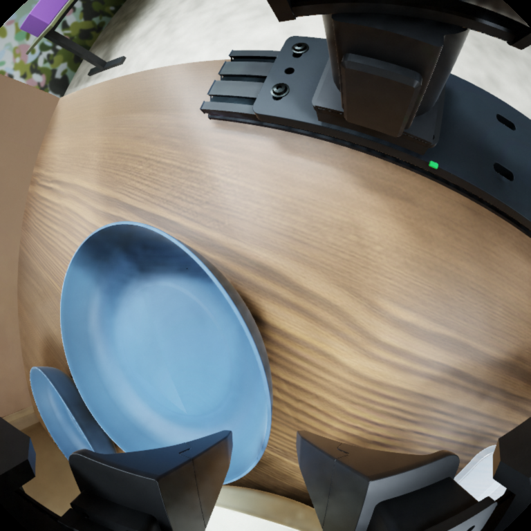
Question: So is the spot at pixel [115, 167] closer to the fingertips, or the spot at pixel [269, 304]?
Answer: The spot at pixel [269, 304]

Question: To line the hand up with the blue bowl at [187, 336], how far left or right, and how far up or down in cm? Round it.
Answer: Left: 6 centimeters / up: 4 centimeters

Question: If you want to line up with the spot at pixel [199, 322], is it a left or a right move?
Answer: Left

Question: How far forward, along the gripper's axis, is the blue bowl at [187, 336] from the tips of the jaws in cm? Round it.
Answer: 6 centimeters

